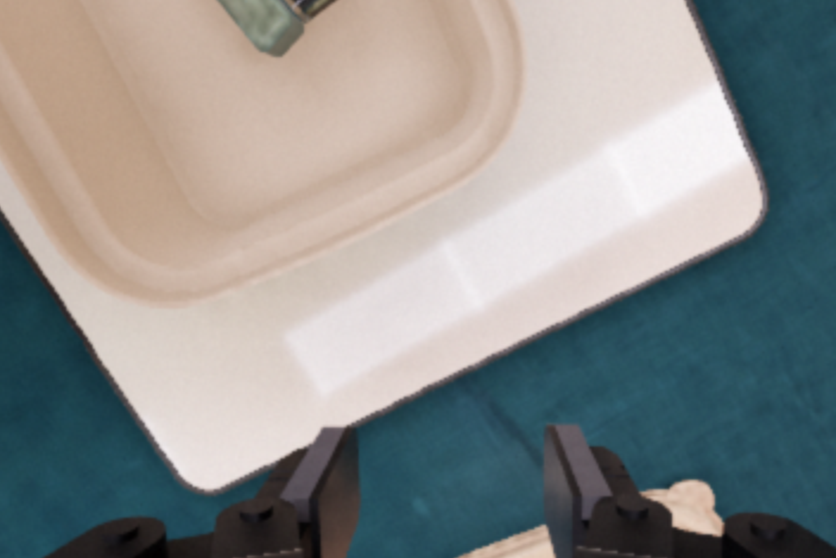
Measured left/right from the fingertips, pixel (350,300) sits 3.5 cm to the left.
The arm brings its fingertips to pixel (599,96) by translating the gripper 4.4 cm to the right, 8.6 cm up and 8.7 cm forward.
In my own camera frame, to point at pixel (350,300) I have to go up.
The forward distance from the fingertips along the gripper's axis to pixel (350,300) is 9.0 cm.
